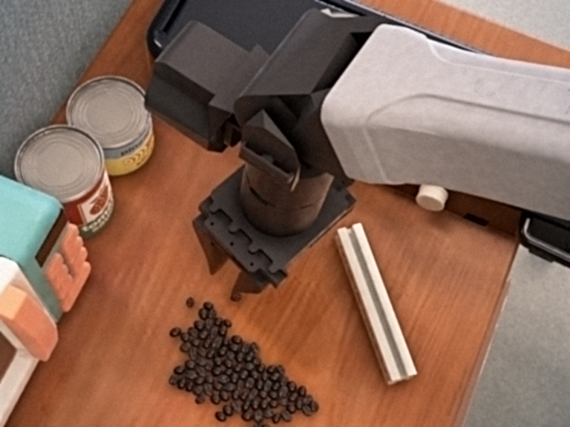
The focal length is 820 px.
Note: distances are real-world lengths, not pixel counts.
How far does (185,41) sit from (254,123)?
9.1cm

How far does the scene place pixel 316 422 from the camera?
64.5 centimetres

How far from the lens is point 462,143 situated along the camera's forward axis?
35.1 cm

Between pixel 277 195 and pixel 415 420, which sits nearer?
pixel 277 195

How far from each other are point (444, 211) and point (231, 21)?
252mm

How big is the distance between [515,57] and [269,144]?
18.08 inches

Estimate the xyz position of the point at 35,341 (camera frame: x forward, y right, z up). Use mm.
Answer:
(549, -167, -86)

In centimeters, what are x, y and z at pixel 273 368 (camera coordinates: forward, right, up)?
(65.4, -0.9, -12.5)

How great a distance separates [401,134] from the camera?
0.37 m

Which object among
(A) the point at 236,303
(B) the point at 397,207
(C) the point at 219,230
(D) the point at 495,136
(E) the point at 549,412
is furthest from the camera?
(E) the point at 549,412

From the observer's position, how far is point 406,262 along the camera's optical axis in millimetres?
704

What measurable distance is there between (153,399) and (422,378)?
0.714ft

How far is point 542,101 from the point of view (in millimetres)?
334

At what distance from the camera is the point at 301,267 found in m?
0.69

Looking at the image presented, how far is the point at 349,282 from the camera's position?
692mm

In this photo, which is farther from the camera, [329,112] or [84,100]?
[84,100]

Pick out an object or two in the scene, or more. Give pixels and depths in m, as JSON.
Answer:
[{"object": "white grooved rail", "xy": [373, 307], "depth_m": 0.664}]

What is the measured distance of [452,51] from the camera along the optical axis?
374 mm
